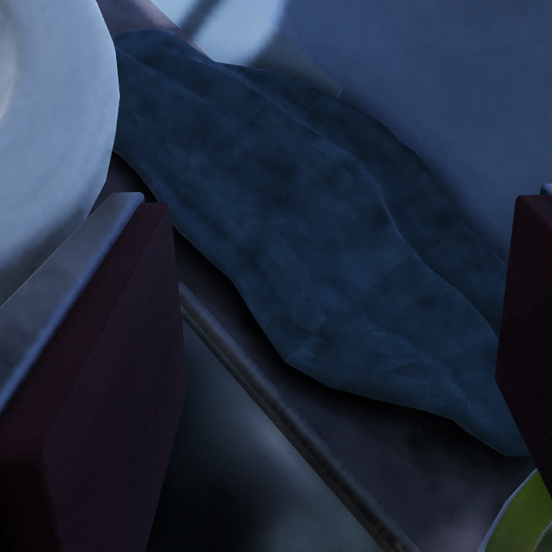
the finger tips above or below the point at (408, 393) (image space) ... above
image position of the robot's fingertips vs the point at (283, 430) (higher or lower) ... higher
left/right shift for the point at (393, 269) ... right by 0.013 metres
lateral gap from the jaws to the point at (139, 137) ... left by 0.037 metres
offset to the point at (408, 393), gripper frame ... right by 0.014 metres, down by 0.033 metres, forward by 0.029 metres
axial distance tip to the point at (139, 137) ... 0.067 metres
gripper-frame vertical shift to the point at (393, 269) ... down by 0.017 metres
